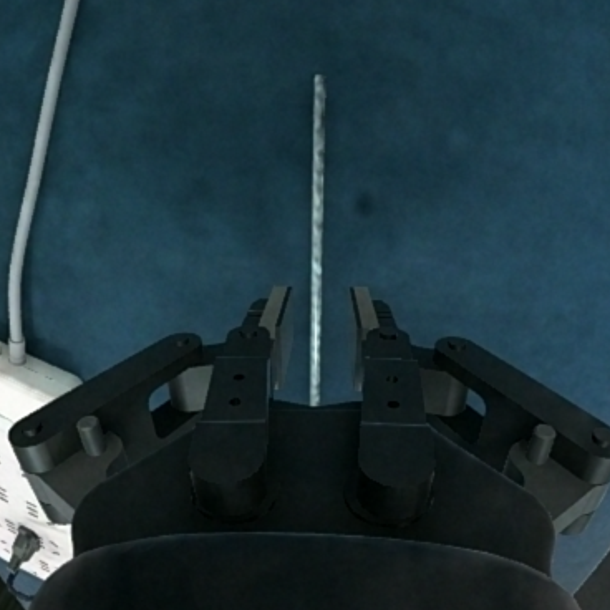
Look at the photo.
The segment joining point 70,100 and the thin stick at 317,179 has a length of 4.7 inches.
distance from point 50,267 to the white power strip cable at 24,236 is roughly 0.9 inches
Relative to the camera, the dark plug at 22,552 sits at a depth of 8.9 inches.
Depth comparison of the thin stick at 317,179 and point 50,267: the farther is point 50,267.
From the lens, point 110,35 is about 5.9 inches away.
